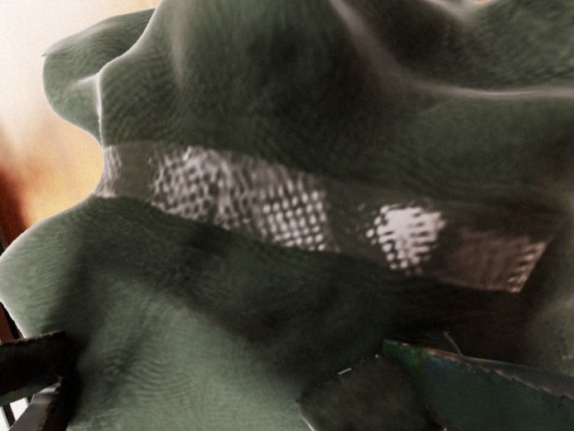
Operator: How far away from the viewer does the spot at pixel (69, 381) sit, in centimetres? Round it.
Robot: ~5 centimetres.
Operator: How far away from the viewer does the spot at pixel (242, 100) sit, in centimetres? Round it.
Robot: ~5 centimetres.
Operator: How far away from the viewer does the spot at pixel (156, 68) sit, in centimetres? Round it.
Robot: ~5 centimetres.
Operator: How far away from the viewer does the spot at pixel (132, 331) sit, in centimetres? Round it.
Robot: ~6 centimetres.
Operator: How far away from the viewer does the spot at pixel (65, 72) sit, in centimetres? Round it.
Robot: ~7 centimetres.
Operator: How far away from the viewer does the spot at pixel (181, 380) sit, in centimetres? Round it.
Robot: ~6 centimetres.
